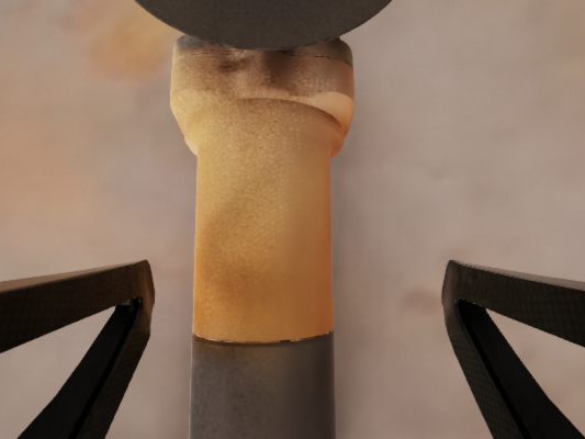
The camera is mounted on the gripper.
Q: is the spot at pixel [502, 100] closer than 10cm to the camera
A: nope
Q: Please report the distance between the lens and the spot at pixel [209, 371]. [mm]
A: 98mm
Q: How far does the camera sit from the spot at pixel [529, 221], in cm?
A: 17cm
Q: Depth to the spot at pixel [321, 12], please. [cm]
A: 9cm
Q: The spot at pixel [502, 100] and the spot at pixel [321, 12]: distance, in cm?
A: 15cm
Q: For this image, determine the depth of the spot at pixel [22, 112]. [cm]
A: 18cm
